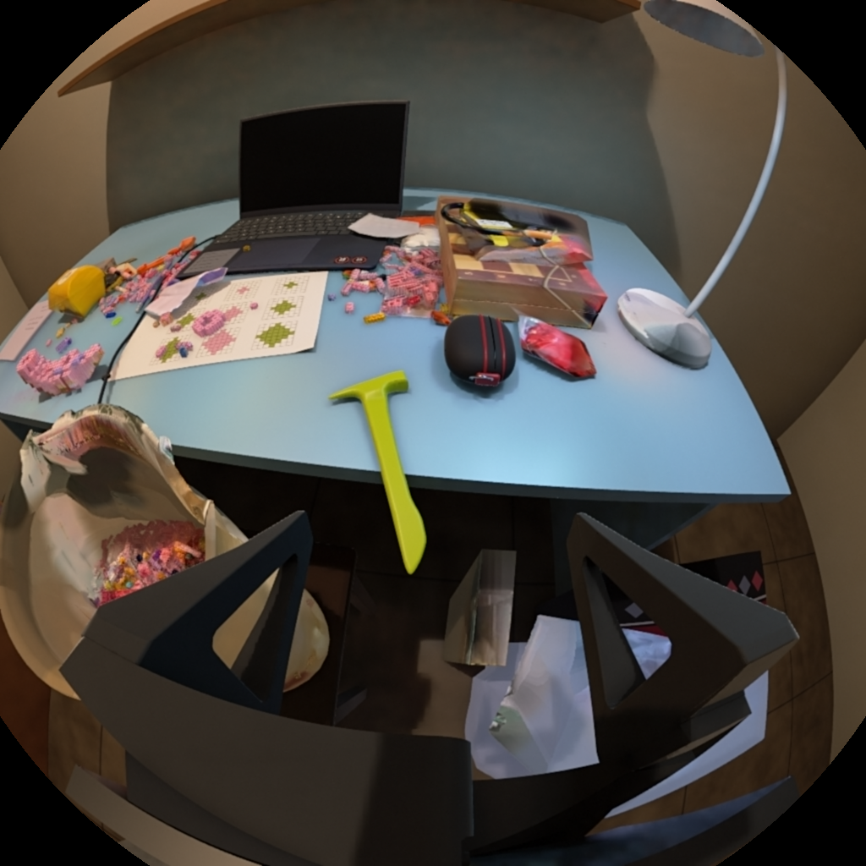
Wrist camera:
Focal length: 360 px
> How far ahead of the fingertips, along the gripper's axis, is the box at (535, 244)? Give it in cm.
Estimated 34.2cm.
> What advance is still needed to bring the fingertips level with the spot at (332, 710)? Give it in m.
The spot at (332, 710): 0.047m.
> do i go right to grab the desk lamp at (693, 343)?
Yes
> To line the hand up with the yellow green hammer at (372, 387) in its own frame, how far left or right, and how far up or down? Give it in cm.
It's 5.5cm to the left and 2.1cm down.
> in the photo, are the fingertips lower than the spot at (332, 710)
No.
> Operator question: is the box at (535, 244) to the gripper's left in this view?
No
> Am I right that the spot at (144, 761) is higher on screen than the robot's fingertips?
No.
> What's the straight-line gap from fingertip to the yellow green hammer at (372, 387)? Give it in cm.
About 19.7cm straight-line.
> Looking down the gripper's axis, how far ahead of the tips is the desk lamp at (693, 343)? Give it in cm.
About 28.5cm along the axis.
